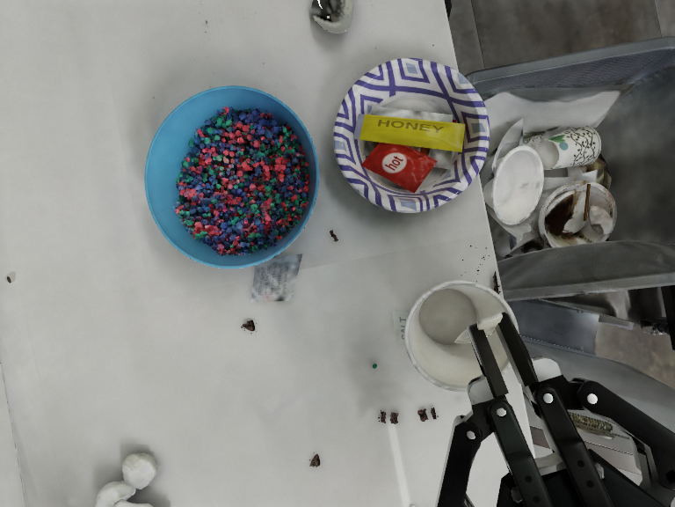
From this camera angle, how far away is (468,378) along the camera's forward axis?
37.7 cm

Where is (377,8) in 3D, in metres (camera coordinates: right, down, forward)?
(0.042, -0.259, 0.482)

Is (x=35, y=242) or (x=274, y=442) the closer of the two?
(x=274, y=442)

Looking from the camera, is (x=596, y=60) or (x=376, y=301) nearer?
(x=376, y=301)

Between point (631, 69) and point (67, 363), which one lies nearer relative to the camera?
point (67, 363)

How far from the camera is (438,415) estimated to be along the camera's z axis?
0.475m

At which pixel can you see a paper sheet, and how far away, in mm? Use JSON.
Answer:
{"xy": [517, 103], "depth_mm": 841}

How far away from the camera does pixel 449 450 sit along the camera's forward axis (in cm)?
22.6

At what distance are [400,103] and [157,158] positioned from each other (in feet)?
0.836

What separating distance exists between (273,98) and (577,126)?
0.762 meters

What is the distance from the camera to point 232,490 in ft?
1.667

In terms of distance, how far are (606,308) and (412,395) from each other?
40.26 inches

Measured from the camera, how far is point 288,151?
0.451m

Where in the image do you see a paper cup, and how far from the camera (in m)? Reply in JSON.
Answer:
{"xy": [578, 150], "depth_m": 0.906}

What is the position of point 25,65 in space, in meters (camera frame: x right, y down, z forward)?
(-0.371, -0.223, 0.542)

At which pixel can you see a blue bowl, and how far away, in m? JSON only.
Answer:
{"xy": [240, 98], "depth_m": 0.449}

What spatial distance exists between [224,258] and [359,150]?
17.7cm

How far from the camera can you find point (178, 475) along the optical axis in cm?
51.7

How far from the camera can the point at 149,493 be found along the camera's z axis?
20.57 inches

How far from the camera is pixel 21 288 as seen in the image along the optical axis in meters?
0.545
